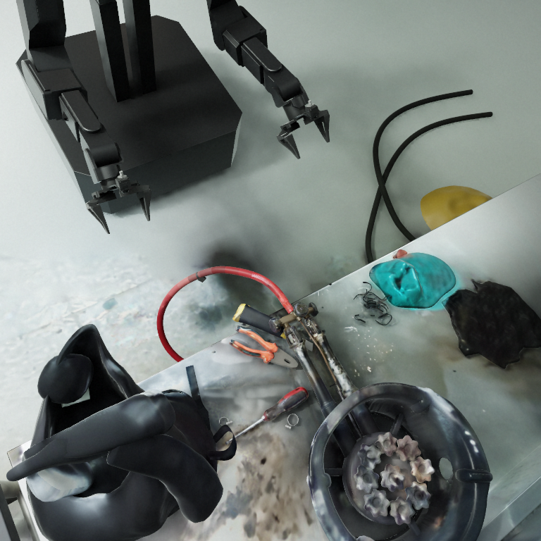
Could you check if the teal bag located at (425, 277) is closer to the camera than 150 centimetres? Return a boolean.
true
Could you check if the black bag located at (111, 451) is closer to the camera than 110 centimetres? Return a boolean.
true
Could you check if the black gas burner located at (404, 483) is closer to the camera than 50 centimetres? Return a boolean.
false
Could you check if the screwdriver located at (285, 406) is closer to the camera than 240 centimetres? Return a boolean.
true
